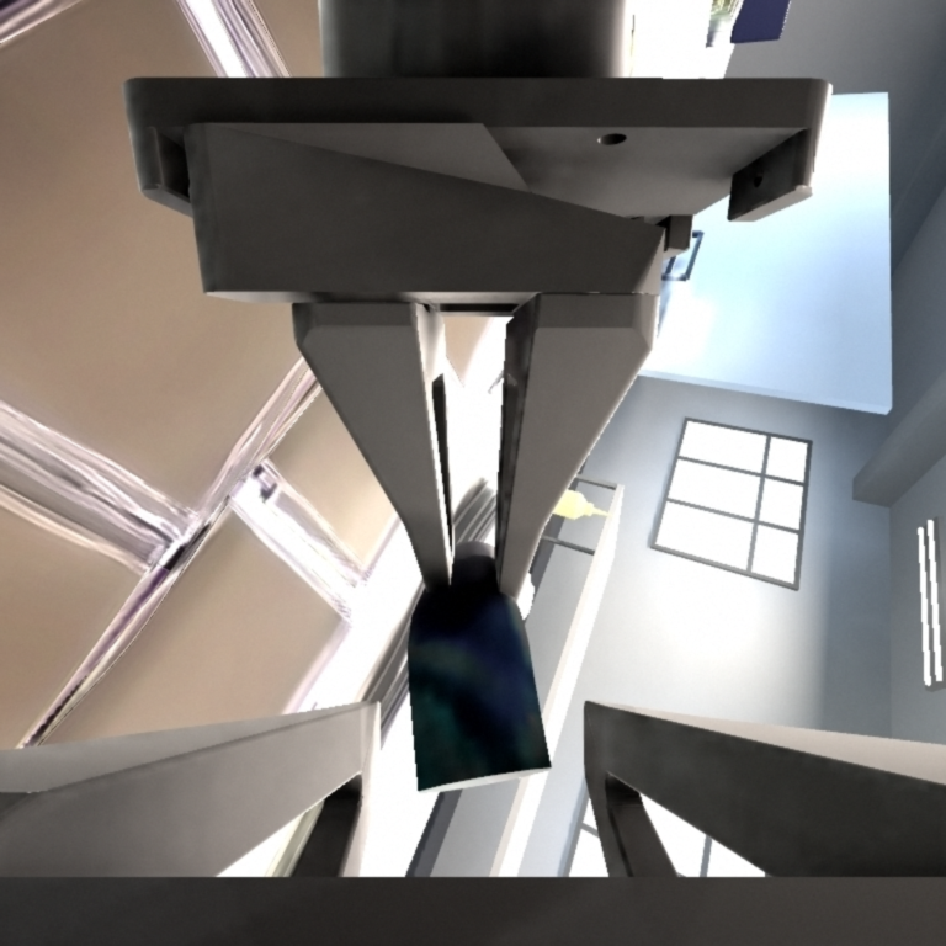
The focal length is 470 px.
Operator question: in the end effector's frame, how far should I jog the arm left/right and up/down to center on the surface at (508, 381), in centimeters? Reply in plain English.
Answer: The sideways and vertical offset from the gripper's axis to the surface at (508, 381) is 0.7 centimetres to the right and 7.6 centimetres up.
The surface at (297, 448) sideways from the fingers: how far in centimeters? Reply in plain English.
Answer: Estimate: 13.9 centimetres to the left.
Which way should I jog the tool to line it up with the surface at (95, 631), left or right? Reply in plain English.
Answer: Left!
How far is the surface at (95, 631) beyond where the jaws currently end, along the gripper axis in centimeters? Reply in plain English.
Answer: 17.1 centimetres ahead.
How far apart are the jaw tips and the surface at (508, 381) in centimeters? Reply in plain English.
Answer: About 8.2 centimetres.
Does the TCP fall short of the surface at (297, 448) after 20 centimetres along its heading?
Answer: yes
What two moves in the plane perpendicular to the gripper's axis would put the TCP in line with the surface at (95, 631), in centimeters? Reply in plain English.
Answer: Shift 21.2 centimetres to the left and 3.3 centimetres down.
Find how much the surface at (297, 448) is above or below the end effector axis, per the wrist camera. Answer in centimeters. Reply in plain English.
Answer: Around 7.6 centimetres up, I think.
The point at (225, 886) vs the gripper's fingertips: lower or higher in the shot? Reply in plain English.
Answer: The point at (225, 886) is lower in the shot.
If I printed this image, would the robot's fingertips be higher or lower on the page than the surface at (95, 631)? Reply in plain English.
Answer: In the image, the robot's fingertips appear lower than the surface at (95, 631).
